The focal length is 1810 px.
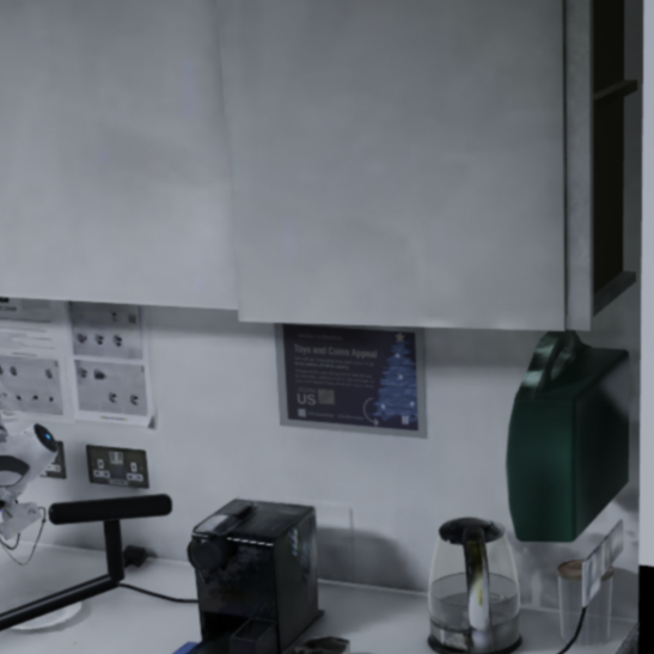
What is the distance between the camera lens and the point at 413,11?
298.3 cm

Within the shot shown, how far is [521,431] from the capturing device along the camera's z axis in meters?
2.994

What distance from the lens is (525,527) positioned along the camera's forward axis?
9.966 feet

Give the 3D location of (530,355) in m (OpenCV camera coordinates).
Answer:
(0.379, 0.054, 3.391)

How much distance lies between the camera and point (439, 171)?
9.961ft

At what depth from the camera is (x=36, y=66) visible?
334.3 centimetres

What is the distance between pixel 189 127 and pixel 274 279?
12.50 inches

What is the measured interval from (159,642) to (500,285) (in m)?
0.989

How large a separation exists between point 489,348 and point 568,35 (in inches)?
28.03

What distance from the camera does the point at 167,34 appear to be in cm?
322.0

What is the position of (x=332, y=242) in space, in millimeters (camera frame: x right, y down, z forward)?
(10, -144, 3125)

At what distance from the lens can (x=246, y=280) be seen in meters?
3.192

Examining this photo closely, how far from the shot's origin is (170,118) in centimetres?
326.0
